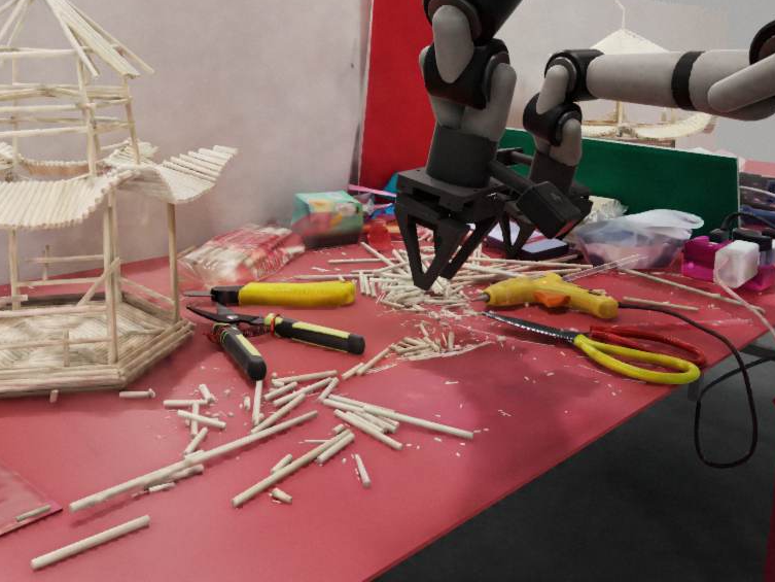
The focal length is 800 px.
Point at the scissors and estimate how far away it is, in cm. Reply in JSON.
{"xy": [691, 367], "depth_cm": 69.3}
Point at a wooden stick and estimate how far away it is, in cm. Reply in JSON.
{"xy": [314, 453], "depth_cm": 53.4}
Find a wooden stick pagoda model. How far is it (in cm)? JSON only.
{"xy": [30, 350], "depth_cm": 68.8}
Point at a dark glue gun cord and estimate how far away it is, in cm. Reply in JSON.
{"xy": [697, 444], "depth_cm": 81.3}
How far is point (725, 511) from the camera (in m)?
1.787
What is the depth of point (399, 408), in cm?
61.6
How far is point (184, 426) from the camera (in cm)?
57.6
